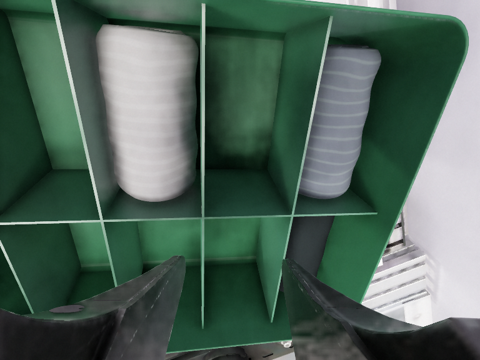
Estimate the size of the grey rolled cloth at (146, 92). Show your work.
Real size ~ 9.9 cm
Opposite edges: (146, 201), (147, 27)
Size in pixels = sqrt((147 - 146)**2 + (201 - 27)**2) = 174 px
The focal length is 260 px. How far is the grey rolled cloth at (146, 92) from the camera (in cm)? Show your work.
Distance from the camera = focal length * real size / size in pixels = 260 * 9.9 / 174 = 14.8 cm
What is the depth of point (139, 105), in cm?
14.2
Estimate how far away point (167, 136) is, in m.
0.155
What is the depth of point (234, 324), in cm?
22.6
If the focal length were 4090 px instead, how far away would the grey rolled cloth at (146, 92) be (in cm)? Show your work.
Distance from the camera = focal length * real size / size in pixels = 4090 * 9.9 / 174 = 232.7 cm
